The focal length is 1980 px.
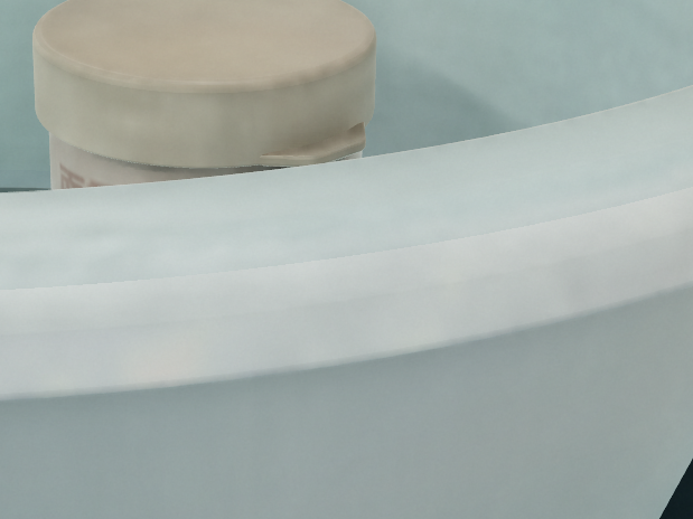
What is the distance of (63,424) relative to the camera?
16.0 cm

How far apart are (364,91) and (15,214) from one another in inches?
6.62

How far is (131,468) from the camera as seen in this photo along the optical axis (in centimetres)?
16.4

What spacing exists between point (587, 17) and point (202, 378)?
0.20 m

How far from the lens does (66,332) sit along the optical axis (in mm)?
137

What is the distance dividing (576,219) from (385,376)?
0.03 metres

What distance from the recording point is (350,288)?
0.465ft

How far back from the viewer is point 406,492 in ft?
0.58

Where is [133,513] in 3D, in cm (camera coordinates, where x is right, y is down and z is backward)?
(-1.8, 2.2, -16.8)

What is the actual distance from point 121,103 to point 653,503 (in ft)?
0.36

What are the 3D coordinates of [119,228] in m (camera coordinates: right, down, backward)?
(-0.016, -0.002, -0.141)

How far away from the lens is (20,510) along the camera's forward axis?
6.50 inches

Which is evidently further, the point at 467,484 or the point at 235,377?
the point at 467,484

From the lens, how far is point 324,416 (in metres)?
0.17

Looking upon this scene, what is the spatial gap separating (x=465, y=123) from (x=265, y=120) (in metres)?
0.06

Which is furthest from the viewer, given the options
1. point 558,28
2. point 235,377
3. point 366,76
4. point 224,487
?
point 558,28

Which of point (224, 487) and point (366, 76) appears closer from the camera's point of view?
point (224, 487)

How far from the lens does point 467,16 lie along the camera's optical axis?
34.0 centimetres

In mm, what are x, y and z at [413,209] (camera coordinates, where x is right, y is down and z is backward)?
(5, -4, -145)

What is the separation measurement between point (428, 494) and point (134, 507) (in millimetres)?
28

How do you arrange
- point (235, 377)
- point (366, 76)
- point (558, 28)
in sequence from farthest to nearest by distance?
point (558, 28), point (366, 76), point (235, 377)

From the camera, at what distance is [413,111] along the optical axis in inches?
13.63

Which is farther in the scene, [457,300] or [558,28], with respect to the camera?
[558,28]
